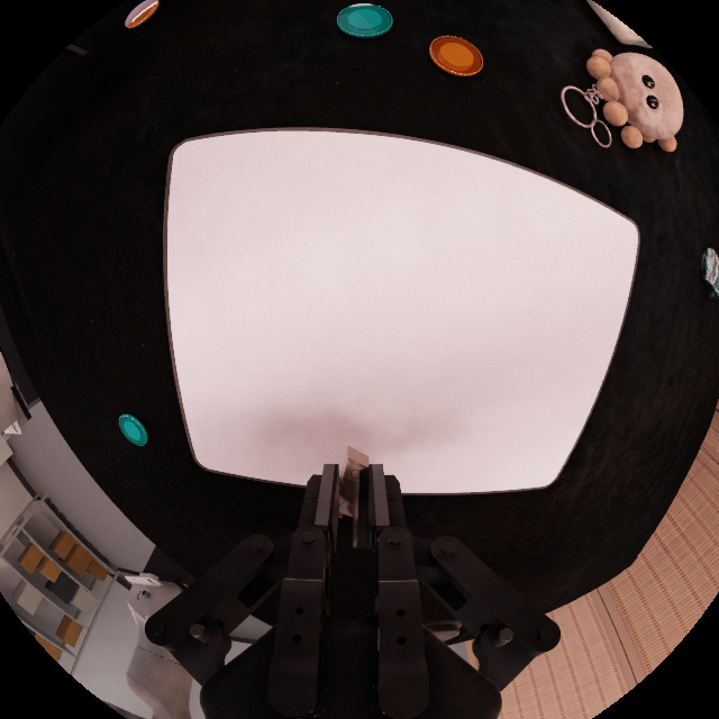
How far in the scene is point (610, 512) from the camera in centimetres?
25.3

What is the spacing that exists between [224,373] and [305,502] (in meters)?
0.096

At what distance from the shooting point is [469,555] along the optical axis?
8.1 cm

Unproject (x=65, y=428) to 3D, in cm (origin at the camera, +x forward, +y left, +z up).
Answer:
(19.8, 31.6, -7.4)

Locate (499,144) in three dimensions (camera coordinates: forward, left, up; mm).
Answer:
(118, -76, 117)

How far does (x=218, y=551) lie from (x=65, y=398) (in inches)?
9.10

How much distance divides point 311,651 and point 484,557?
0.993ft

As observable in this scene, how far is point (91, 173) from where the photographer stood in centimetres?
11.3

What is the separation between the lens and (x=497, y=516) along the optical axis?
0.229 m

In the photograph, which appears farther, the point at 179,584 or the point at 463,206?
the point at 179,584

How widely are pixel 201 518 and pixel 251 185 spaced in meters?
0.286

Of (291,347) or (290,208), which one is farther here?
(291,347)

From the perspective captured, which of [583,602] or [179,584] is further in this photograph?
[583,602]

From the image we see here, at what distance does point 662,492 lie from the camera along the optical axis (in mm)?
257

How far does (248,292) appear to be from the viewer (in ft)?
0.486

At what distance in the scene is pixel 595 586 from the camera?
0.409 m

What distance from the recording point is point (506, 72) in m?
0.097

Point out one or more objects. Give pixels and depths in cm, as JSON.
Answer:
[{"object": "white board", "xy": [372, 263], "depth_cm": 14.3}]
